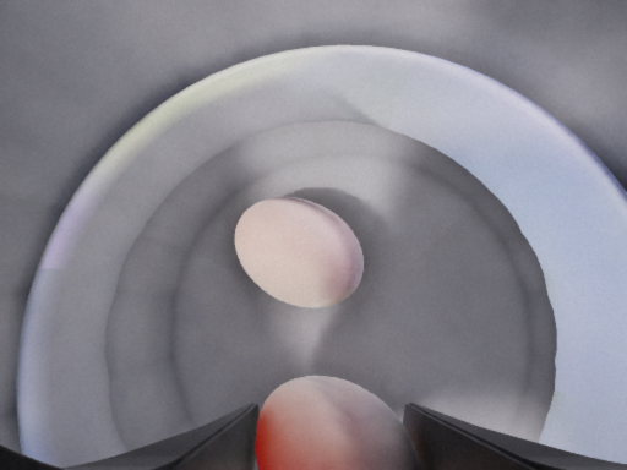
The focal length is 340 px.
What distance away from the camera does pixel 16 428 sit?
0.10 metres

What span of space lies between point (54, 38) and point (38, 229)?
0.181ft

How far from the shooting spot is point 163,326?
152mm

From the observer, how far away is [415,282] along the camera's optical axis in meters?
0.15

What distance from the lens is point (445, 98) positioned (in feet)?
0.40

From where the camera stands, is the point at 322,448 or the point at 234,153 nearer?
the point at 322,448

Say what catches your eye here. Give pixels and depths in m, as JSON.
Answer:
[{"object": "white round container", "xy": [443, 109], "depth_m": 0.128}]

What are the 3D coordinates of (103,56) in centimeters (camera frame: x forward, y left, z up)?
(9.0, 5.5, 4.7)

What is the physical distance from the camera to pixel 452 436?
0.248ft

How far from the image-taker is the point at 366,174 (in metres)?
0.16

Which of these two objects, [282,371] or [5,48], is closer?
[5,48]

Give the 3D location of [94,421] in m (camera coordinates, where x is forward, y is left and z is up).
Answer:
(0.122, 0.078, -0.067)

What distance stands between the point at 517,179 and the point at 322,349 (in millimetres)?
106

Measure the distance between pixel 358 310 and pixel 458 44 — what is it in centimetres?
10.9

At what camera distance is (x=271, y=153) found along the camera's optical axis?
0.16m

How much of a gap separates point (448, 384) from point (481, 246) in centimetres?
6.2

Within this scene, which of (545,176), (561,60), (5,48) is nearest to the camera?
(5,48)

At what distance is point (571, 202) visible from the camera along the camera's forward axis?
0.12 m
